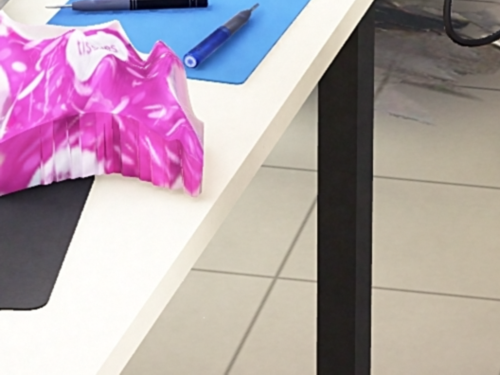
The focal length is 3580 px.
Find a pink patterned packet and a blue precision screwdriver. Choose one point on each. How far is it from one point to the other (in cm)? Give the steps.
Pink patterned packet: at (91, 77), depth: about 262.9 cm
Blue precision screwdriver: at (198, 54), depth: about 282.1 cm
Difference across the image: about 6.5 cm
Depth difference = 282.1 - 262.9 = 19.2 cm
Distance = sqrt(difference across the image^2 + depth difference^2) = sqrt(6.5^2 + 19.2^2) = 20.3 cm
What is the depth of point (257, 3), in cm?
295.0
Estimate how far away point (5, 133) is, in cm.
258.6
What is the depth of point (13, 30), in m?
2.648
